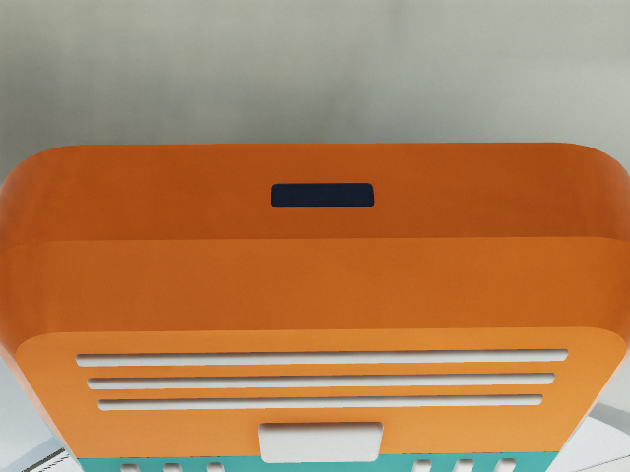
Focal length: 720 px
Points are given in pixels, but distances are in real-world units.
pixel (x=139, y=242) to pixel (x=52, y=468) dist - 27.2 cm
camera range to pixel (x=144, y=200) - 5.7 cm
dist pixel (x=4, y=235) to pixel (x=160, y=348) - 1.5 cm
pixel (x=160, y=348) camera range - 5.7 cm
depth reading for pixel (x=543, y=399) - 6.5 cm
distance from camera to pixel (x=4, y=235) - 5.6 cm
